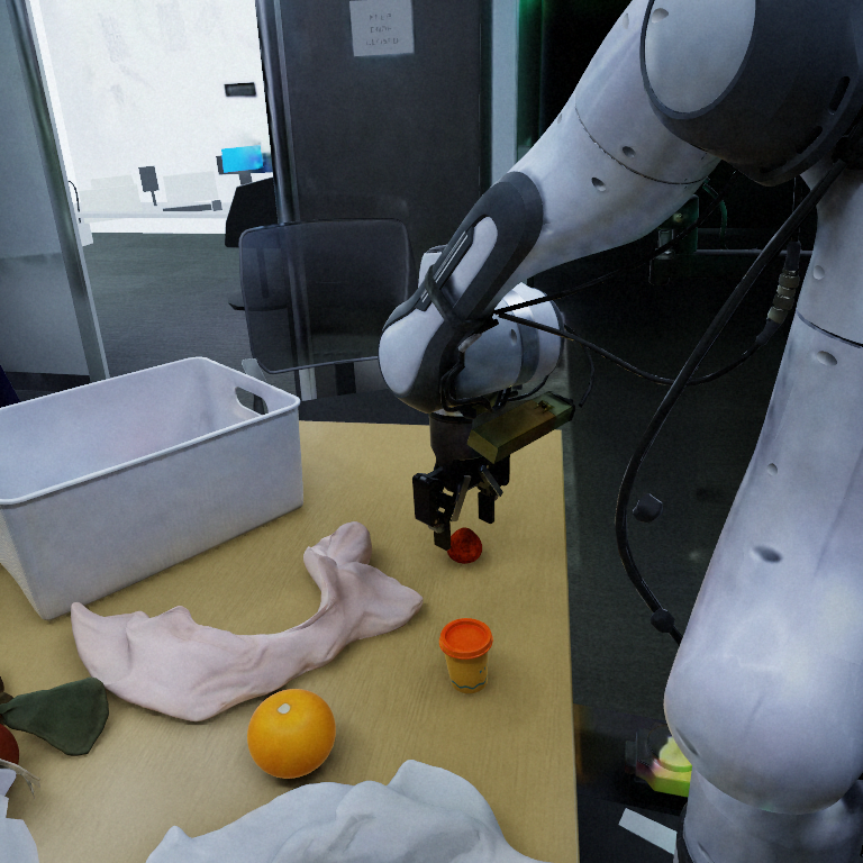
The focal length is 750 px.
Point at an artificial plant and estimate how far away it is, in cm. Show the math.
Location: (67, 718)
Endpoints: (49, 688), (65, 753)
Size in the image = sqrt((65 - 49)^2 + (753 - 688)^2) = 67 px
Real size ≈ 5.9 cm
Distance from the camera = focal length * real size / size in the image = 750 * 5.9 / 67 = 66.0 cm
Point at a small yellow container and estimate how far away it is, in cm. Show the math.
Location: (469, 672)
Endpoints: (449, 673), (487, 672)
Size in the image = sqrt((487 - 449)^2 + (673 - 672)^2) = 38 px
Real size ≈ 3.7 cm
Distance from the camera = focal length * real size / size in the image = 750 * 3.7 / 38 = 73.0 cm
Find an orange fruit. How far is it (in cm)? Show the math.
Location: (281, 737)
Endpoints: (291, 689), (291, 778)
Size in the image = 778 - 689 = 89 px
Real size ≈ 7.0 cm
Distance from the camera = focal length * real size / size in the image = 750 * 7.0 / 89 = 59.0 cm
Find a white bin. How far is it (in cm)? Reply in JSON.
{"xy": [130, 470], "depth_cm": 84.5}
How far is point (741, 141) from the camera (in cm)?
34.3
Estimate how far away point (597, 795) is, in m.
0.768
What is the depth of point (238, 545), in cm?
97.2
